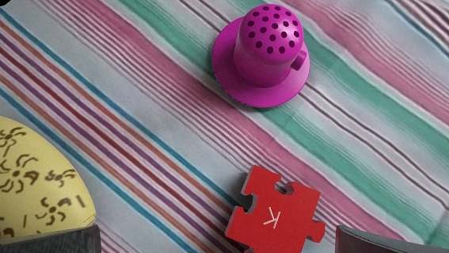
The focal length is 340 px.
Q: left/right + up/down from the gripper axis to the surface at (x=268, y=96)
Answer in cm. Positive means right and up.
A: [2.0, 3.3]
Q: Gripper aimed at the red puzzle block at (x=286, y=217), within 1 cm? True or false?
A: False
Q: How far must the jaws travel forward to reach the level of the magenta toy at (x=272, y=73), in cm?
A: 8.4
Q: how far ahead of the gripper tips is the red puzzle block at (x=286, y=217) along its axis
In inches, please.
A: 2.5
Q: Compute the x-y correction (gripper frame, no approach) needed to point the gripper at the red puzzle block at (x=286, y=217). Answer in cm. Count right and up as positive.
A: [2.7, -2.1]
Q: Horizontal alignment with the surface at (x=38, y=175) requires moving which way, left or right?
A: left
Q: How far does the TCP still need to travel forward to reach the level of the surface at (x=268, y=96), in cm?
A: 10.0
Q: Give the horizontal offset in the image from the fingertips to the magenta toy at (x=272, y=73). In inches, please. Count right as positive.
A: 0.8
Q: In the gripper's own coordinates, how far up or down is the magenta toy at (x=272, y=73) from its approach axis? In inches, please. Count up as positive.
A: 1.8
